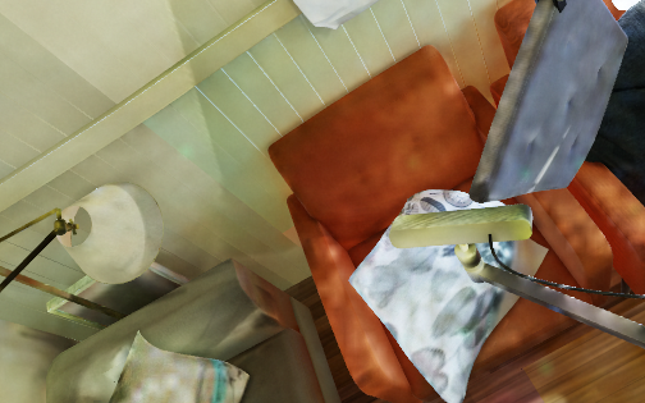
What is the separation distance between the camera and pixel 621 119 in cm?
128.8

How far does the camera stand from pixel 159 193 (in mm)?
1655

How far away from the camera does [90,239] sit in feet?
4.358

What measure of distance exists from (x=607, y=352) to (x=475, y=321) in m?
0.651

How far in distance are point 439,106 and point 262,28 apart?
56.8 cm

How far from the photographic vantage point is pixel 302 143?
1596mm

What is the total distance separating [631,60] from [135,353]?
157.0 cm

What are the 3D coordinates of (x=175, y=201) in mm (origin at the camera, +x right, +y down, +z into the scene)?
(-460, -1, 1707)

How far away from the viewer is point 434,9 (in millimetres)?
1477

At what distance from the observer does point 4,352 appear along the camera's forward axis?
1.836 m

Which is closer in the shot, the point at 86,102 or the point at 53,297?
the point at 86,102

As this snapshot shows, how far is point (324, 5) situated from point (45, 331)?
5.234ft

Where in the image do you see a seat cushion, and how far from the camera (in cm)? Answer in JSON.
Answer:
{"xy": [535, 155], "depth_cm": 102.4}

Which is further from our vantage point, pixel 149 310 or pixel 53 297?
pixel 53 297

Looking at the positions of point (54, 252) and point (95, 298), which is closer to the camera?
point (54, 252)

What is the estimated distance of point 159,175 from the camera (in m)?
1.595

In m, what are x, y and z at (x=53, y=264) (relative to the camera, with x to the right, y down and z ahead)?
(-0.862, 0.200, 1.755)

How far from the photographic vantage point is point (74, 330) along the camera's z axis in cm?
210.6
